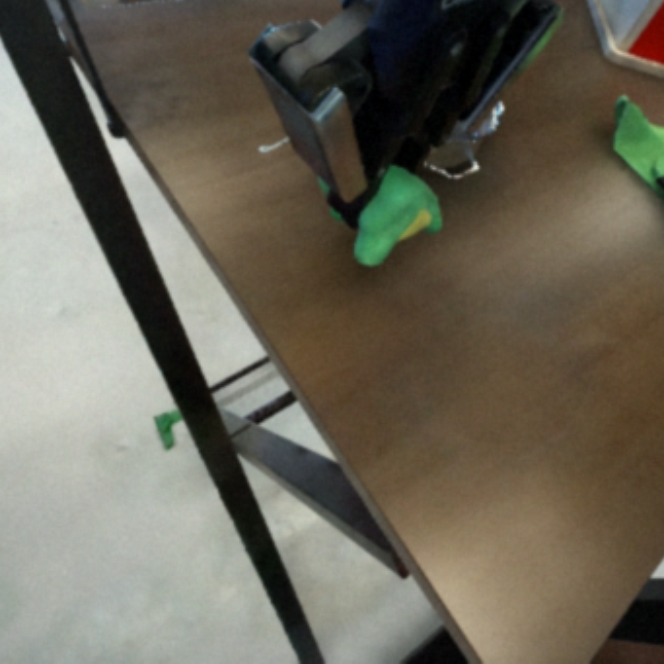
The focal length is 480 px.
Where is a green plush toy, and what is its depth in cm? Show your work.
Pixel: (415, 209)
Edges: (373, 266), (424, 182)
Apparent size = sqrt((424 - 373)**2 + (266 - 182)**2) = 98 px
Actual size ~ 4.6 cm
Distance from the camera = focal length * actual size / apparent size = 480 * 4.6 / 98 = 22.5 cm
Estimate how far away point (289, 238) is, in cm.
25.7
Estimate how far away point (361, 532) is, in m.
0.23
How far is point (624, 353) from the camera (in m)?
0.27
